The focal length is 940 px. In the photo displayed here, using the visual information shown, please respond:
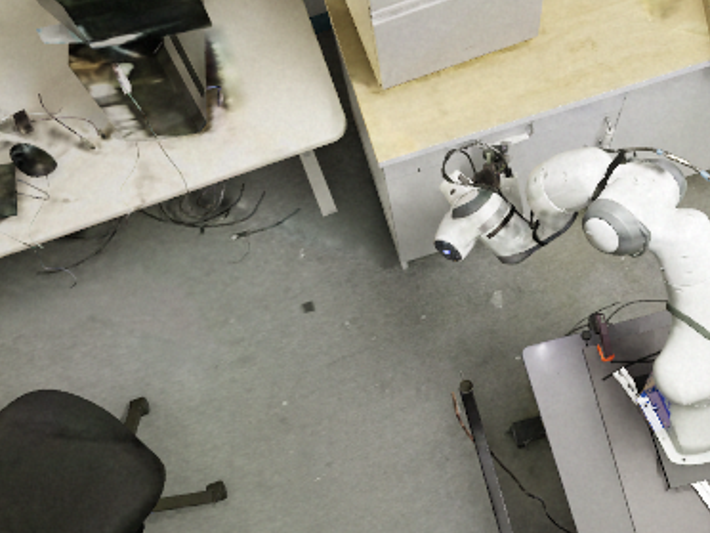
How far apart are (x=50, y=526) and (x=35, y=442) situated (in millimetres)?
222

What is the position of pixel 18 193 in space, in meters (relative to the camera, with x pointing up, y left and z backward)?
(0.188, 0.872, -2.434)

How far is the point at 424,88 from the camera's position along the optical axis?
7.220 ft

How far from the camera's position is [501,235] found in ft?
6.419

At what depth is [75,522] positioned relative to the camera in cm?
240.0

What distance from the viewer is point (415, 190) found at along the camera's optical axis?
2413mm

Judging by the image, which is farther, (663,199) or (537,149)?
(537,149)

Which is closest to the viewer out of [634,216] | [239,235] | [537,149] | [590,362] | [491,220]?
[634,216]

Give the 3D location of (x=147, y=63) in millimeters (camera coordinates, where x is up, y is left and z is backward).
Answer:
(454, 465, -2103)

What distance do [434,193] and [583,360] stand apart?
2.010ft

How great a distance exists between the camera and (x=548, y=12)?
223.0 centimetres

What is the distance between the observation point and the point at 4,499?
2.434 metres

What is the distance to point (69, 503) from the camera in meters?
2.416

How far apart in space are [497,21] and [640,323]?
74.9cm

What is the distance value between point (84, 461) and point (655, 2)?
181.8 cm

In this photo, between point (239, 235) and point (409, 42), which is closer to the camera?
point (409, 42)

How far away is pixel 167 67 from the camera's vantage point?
2.143 m
